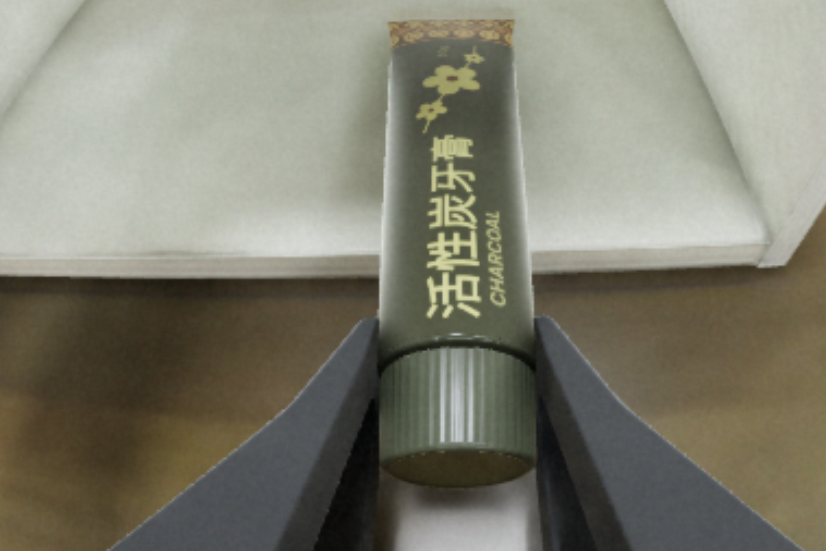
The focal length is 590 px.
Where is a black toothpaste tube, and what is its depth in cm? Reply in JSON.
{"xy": [434, 188], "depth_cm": 11.7}
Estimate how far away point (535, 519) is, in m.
0.126
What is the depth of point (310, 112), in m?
0.196
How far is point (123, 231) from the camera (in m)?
0.168
